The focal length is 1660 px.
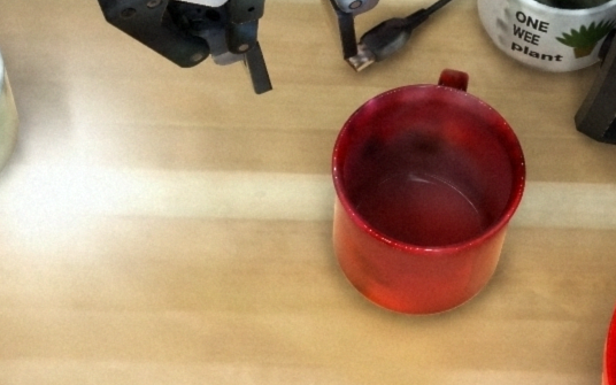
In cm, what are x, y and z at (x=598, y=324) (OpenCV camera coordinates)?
(14.2, 6.5, 80.5)

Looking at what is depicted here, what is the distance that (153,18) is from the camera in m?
0.600

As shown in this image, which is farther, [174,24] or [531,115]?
[531,115]

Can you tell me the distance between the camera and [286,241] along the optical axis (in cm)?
82.3

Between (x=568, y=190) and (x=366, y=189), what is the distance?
4.09 inches

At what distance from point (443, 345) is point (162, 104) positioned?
0.193 meters

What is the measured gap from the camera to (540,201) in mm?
837

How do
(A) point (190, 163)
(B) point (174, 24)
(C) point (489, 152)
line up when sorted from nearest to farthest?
1. (B) point (174, 24)
2. (C) point (489, 152)
3. (A) point (190, 163)

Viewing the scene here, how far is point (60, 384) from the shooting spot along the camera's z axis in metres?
0.785

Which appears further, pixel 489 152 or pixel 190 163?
pixel 190 163

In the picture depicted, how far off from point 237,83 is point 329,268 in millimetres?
116

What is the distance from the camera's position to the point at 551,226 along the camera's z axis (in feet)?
2.723

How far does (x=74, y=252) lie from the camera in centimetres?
81.8

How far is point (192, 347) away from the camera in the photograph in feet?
2.610

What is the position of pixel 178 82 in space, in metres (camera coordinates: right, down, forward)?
(-0.066, -0.057, 0.866)

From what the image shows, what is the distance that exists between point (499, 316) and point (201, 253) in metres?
0.149

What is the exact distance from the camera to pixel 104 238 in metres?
0.822
